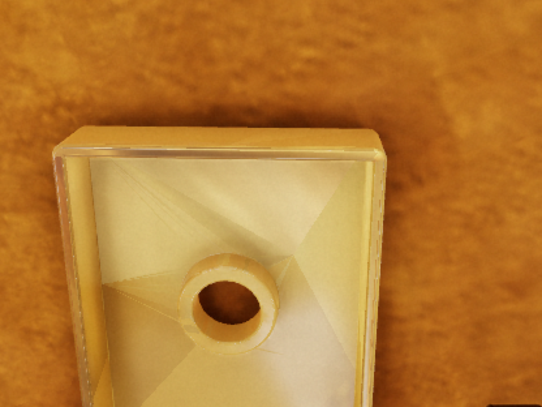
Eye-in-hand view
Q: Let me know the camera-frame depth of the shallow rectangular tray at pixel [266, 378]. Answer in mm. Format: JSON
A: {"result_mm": 100}
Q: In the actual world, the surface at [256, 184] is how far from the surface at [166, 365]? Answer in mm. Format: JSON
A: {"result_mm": 32}
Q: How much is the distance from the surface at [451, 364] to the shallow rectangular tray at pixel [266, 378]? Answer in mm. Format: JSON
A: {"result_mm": 28}
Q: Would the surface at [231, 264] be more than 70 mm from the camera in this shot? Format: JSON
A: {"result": true}
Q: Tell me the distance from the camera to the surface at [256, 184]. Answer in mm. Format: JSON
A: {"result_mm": 89}
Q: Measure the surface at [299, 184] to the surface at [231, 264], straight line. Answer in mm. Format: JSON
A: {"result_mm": 14}
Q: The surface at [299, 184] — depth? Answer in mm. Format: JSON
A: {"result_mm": 89}
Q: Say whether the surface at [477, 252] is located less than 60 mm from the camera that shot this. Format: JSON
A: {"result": false}
